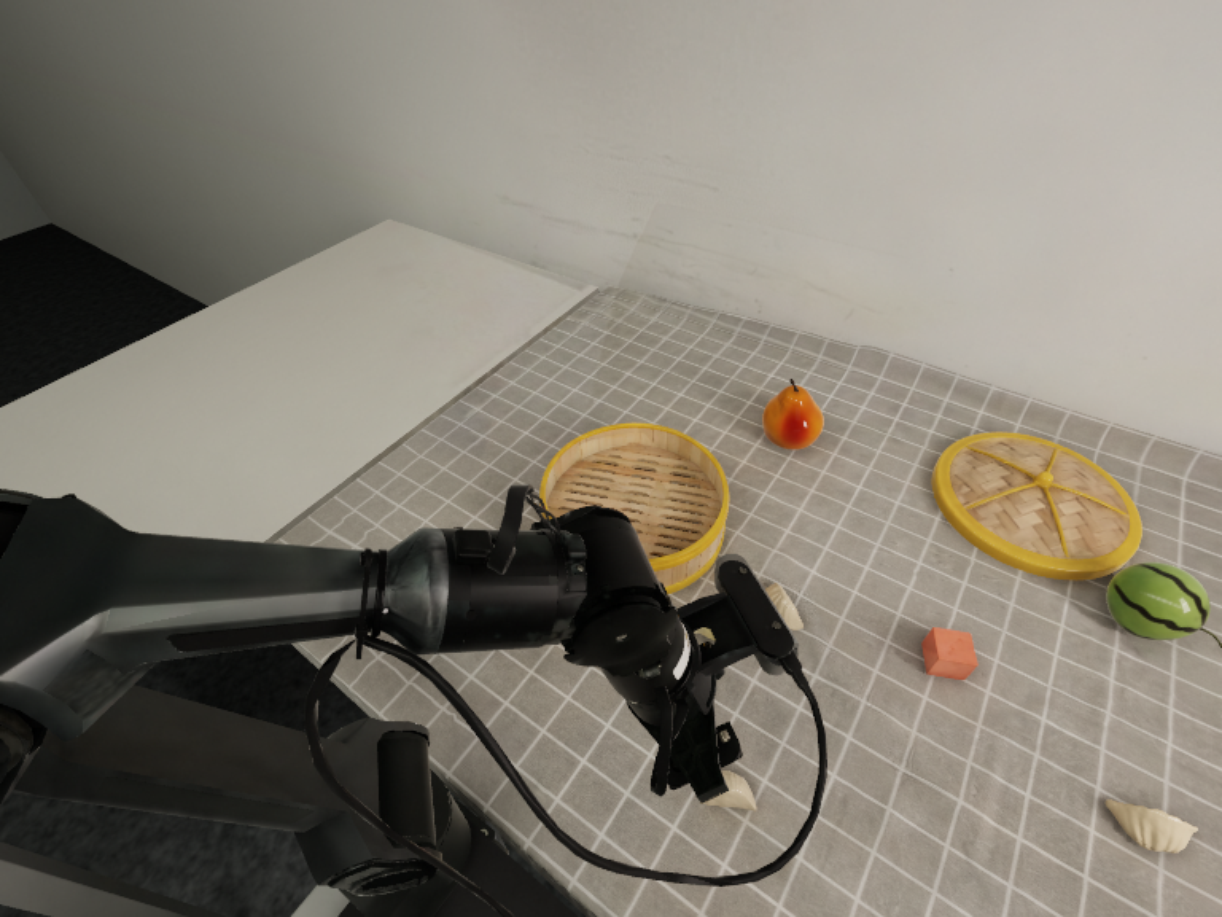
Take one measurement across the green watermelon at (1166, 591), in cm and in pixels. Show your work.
Physical size ≈ 7.2 cm
Endpoints: (1161, 639), (1169, 565)
Apparent size = √((1169 - 1161)² + (639 - 565)²) = 74 px
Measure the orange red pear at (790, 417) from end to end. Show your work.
Physical size ≈ 8.0 cm
Endpoints: (771, 398), (814, 441)
Apparent size = √((814 - 771)² + (441 - 398)²) = 61 px
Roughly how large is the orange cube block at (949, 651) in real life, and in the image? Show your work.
Physical size ≈ 4.7 cm
Endpoints: (945, 677), (953, 630)
Apparent size = √((953 - 945)² + (677 - 630)²) = 48 px
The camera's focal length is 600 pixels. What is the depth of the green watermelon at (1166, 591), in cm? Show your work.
Distance = focal length × physical size / apparent size = 600 × 7.2 / 74 = 58.4 cm
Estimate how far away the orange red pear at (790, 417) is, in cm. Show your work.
Distance = focal length × physical size / apparent size = 600 × 8.0 / 61 = 78.7 cm
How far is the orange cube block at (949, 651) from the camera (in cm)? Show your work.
Distance = focal length × physical size / apparent size = 600 × 4.7 / 48 = 58.8 cm
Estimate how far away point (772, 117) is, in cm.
80.8
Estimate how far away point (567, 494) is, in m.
0.744
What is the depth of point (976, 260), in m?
0.770
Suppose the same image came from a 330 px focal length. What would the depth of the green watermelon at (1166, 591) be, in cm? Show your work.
Distance = focal length × physical size / apparent size = 330 × 7.2 / 74 = 32.1 cm
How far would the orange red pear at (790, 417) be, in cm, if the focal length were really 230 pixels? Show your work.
Distance = focal length × physical size / apparent size = 230 × 8.0 / 61 = 30.2 cm
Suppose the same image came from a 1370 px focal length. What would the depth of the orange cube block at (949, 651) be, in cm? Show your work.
Distance = focal length × physical size / apparent size = 1370 × 4.7 / 48 = 134.1 cm
